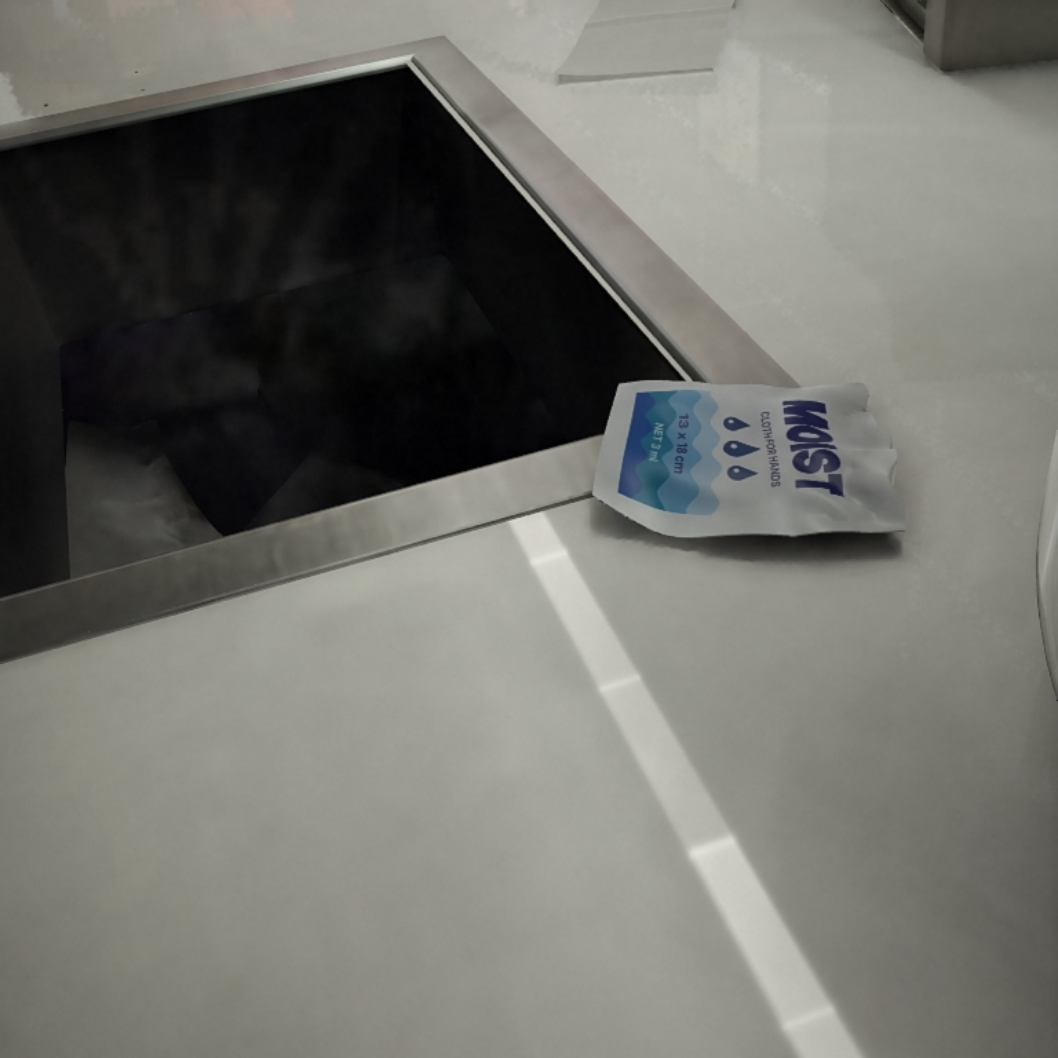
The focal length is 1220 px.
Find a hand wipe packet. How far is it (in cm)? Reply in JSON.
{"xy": [755, 441], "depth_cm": 22.4}
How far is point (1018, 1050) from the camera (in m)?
0.138
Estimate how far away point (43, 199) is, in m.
0.429
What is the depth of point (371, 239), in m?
0.474
